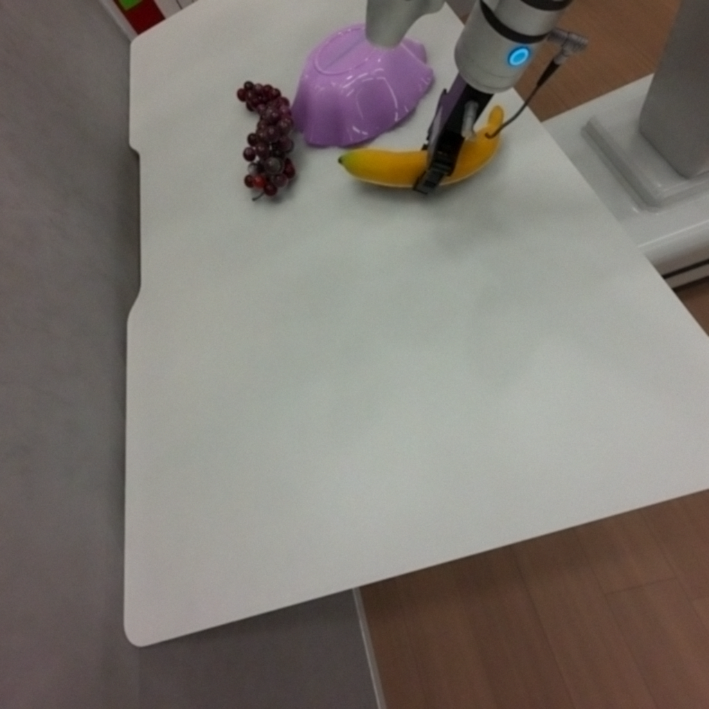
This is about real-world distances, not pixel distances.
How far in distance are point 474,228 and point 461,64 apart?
16.9cm

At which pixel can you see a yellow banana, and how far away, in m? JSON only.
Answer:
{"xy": [377, 165], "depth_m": 0.452}

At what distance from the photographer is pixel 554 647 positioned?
2.790 ft

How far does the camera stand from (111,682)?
36.4 centimetres

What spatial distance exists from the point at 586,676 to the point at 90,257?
1.207m

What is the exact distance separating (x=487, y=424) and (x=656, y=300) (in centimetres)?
18.8

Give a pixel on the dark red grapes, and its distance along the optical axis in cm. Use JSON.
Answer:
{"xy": [275, 113], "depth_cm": 51.9}

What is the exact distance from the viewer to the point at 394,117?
0.527m

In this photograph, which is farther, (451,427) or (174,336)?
(174,336)

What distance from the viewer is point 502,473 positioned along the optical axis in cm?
33.9

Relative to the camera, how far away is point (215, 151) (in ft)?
2.124

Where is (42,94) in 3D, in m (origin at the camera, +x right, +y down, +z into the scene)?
(-0.460, -0.384, 0.576)

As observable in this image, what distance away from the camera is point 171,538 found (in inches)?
16.17

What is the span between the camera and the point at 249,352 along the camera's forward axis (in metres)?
0.471

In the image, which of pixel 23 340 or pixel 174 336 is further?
pixel 174 336

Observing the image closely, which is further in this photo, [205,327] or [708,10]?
[708,10]

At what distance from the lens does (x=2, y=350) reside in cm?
38.7

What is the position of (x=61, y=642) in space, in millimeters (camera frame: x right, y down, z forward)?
(-256, 251, 340)

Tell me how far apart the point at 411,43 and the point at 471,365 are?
18.97 inches
